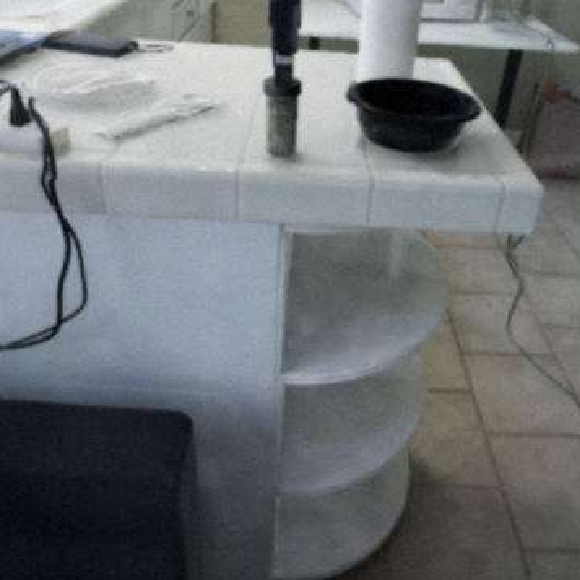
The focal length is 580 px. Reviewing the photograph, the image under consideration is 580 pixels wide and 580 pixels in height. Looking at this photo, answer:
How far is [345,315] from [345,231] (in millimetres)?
279

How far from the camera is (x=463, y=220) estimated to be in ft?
2.210

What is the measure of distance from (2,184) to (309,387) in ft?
2.336

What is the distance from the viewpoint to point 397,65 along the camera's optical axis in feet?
2.796

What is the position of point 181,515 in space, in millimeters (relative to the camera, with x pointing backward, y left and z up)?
(-752, 128, -269)

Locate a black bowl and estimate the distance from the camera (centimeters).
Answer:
(416, 127), 68.7 centimeters

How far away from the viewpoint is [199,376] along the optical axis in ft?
2.843

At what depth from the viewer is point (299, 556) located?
47.93 inches

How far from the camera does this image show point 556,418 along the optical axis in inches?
62.77

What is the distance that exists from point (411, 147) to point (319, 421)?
60.5 cm

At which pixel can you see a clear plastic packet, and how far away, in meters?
(194, 106), 0.795 meters

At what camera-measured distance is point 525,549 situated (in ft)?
4.292

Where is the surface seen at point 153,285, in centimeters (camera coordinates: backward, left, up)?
(-77.0, 17.4, 1.0)

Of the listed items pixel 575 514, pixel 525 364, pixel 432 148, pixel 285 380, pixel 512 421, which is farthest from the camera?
pixel 525 364

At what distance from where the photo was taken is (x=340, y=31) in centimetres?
213.8

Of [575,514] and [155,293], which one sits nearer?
[155,293]

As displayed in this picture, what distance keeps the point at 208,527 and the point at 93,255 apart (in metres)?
0.582

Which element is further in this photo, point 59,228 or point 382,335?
point 382,335

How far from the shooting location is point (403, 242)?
3.280 feet
